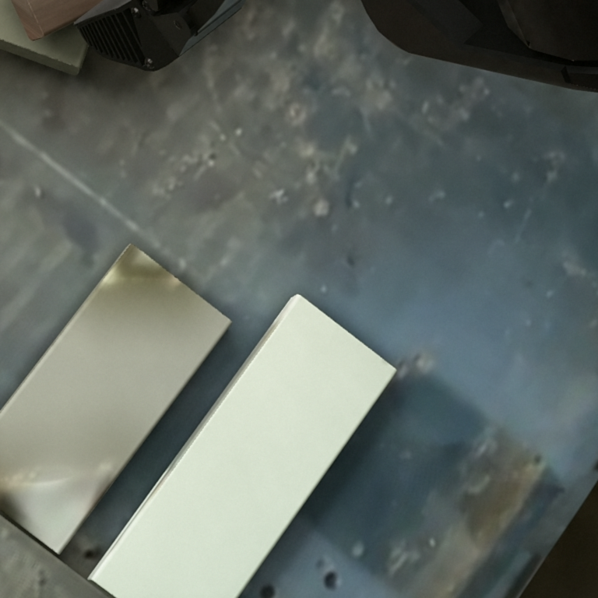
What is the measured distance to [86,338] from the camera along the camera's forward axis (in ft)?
2.648

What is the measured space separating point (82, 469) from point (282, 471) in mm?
74

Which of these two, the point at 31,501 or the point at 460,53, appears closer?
the point at 460,53

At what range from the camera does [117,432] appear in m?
0.805

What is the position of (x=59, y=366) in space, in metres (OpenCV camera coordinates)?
(-0.086, 0.024, 0.803)

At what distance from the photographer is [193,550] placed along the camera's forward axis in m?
0.806

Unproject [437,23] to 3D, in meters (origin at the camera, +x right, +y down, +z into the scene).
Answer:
(0.030, -0.060, 0.488)

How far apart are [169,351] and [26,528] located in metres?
0.082

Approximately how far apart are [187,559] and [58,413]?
0.070 meters

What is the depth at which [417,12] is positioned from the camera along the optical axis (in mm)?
490

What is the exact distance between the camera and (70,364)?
804 mm

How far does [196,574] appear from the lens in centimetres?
80.5

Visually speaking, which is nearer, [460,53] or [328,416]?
[460,53]

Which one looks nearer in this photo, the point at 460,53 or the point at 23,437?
the point at 460,53

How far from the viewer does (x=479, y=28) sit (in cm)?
48.9

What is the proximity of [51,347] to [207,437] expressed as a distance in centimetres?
6.5

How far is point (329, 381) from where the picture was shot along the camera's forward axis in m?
0.827

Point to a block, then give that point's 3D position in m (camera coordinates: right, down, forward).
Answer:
[153,332], at (-0.053, 0.012, 0.813)
